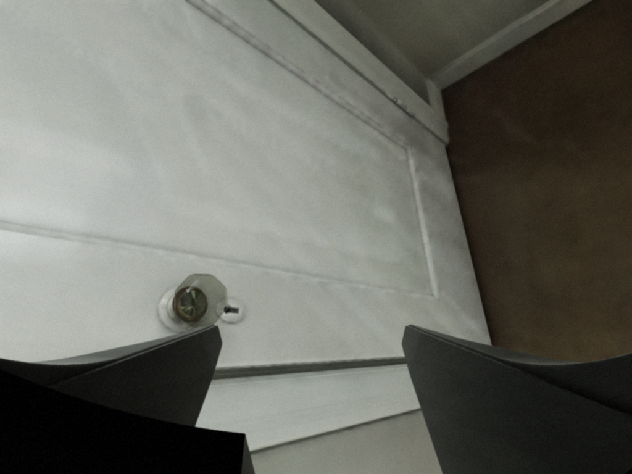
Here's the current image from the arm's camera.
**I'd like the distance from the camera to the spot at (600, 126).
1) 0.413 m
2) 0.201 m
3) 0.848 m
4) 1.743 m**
3

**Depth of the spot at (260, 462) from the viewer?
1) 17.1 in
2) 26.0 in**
1

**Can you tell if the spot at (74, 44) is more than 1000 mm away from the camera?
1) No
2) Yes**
1

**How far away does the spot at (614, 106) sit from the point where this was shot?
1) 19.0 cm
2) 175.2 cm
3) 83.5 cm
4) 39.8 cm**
3

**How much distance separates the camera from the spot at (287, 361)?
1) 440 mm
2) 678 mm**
1

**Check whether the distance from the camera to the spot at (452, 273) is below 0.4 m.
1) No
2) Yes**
1

